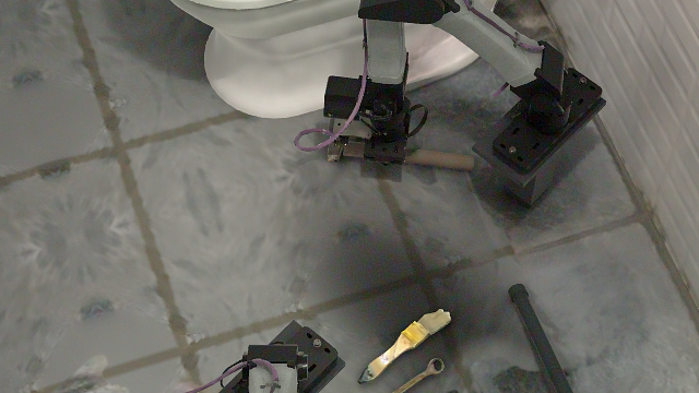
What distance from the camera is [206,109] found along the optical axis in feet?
9.363

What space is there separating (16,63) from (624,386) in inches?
47.03

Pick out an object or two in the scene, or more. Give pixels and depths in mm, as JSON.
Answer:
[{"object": "paintbrush", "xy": [435, 320], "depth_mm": 2633}, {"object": "hammer", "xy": [410, 157], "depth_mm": 2781}]

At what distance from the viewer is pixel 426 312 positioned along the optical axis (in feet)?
8.711

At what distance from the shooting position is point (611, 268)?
2.700 meters

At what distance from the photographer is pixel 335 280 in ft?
8.807

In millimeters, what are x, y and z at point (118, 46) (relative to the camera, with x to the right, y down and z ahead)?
(-411, -268, 2922)

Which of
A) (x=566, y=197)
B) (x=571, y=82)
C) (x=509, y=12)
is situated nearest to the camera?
(x=571, y=82)

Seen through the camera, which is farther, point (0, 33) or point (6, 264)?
point (0, 33)

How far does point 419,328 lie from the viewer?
262.6 centimetres

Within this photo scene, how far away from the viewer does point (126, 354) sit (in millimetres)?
2613

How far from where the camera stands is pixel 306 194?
2.767m

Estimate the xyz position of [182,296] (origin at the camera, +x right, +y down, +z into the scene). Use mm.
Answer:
(-271, 162, 2667)

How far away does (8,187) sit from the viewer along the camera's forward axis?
277.0 cm

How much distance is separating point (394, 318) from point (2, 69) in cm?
84.1

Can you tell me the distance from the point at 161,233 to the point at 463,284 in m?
0.509

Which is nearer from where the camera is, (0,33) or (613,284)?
(613,284)

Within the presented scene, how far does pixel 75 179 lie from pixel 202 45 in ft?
1.136
